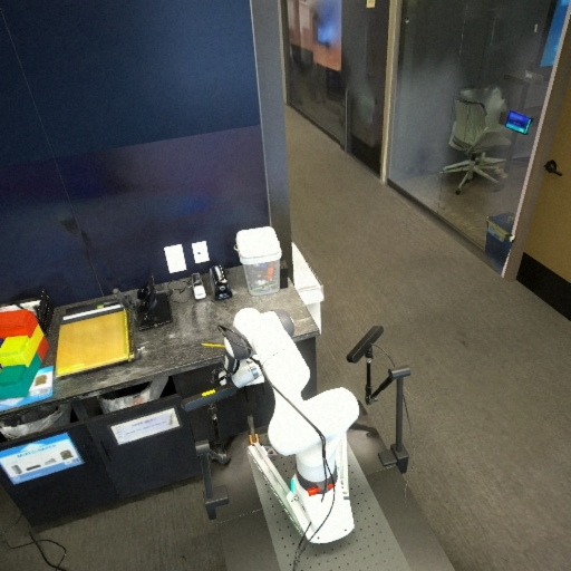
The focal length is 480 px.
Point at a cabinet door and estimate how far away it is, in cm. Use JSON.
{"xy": [145, 456], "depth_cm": 220.5}
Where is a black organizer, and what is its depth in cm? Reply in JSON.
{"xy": [46, 315], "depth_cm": 227.7}
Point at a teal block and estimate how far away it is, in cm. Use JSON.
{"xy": [13, 376], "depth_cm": 183.7}
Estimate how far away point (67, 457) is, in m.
2.049
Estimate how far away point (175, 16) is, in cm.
180.8
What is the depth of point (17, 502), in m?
2.102
